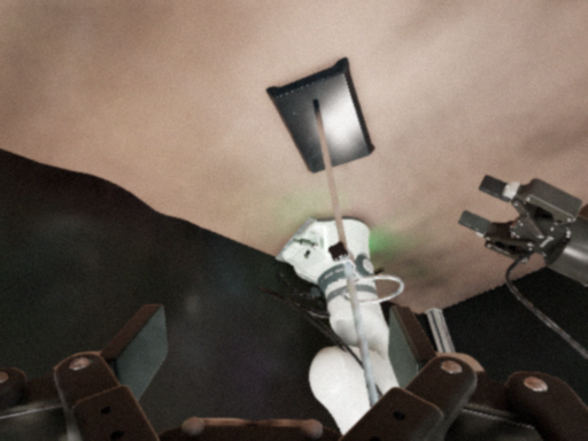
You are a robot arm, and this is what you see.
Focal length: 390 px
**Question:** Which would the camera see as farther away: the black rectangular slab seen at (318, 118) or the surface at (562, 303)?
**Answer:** surface at (562, 303)

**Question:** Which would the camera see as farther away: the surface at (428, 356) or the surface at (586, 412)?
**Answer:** surface at (428, 356)

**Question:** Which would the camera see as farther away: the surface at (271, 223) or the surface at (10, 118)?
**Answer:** surface at (271, 223)

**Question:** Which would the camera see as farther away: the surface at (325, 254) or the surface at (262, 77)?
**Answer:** surface at (325, 254)

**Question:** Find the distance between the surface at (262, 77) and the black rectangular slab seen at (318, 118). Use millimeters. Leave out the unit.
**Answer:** 112

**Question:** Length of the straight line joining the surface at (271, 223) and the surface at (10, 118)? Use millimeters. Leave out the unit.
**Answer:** 524

